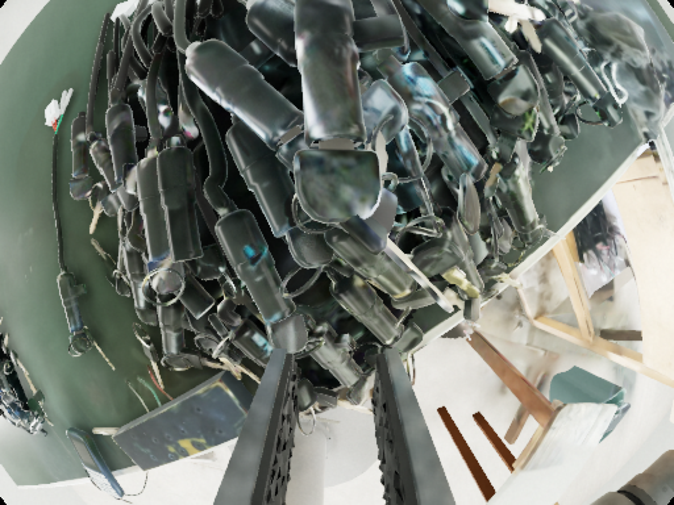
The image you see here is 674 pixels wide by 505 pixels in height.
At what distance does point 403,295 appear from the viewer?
0.474 ft

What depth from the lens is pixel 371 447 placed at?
72.7cm

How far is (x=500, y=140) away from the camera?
0.113m

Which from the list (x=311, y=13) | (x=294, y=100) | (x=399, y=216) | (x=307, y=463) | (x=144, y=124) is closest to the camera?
(x=311, y=13)

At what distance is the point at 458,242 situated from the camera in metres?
0.124

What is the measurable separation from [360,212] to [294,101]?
0.216 ft

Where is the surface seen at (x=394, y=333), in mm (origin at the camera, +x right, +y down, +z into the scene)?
(36, 52, 175)

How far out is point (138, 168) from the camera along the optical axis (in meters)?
0.125

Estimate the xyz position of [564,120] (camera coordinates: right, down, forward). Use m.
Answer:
(0.156, -0.091, 0.138)

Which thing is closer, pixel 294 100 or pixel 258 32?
pixel 258 32

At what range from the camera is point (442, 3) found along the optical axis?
0.272ft

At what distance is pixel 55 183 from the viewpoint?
190 mm

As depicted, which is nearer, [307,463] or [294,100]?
[294,100]

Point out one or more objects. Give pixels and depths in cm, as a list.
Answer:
- ignition switch (238, 75): 8.7 cm
- dark grey cylinder (337, 63): 6.5 cm
- dark rectangular block (215, 409): 18.2 cm

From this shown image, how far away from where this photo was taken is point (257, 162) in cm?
11.3

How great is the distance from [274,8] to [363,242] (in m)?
0.092

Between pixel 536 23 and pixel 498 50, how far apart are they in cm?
5.5

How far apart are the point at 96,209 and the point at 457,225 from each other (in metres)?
0.277
